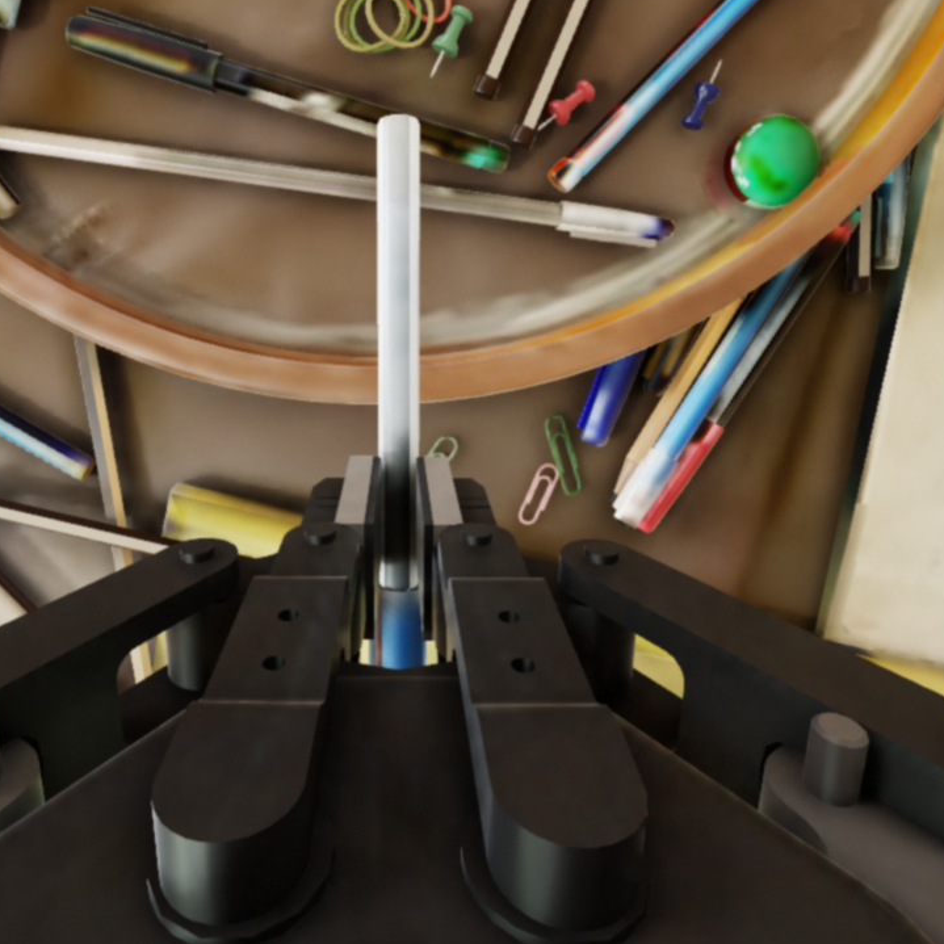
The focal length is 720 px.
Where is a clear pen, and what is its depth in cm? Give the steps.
Pixel: (395, 145)
Edge pixels: (398, 114), (398, 589)
Size in the image = 589 - 114 = 475 px
Actual size: about 9.8 cm
Depth = focal length * actual size / size in the image = 720 * 9.8 / 475 = 14.9 cm
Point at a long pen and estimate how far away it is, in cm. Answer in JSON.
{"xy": [108, 156], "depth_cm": 23.7}
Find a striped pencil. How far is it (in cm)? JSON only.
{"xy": [580, 8], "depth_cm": 23.1}
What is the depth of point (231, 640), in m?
0.079
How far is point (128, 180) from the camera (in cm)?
24.6
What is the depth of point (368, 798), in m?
0.066
